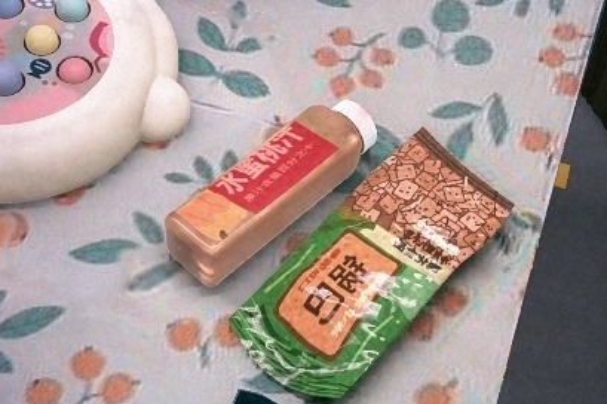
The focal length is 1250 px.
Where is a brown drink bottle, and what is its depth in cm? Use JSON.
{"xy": [278, 167], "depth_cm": 81.9}
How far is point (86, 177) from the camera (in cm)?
84.1
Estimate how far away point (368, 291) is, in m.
0.795
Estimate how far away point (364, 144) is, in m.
0.862
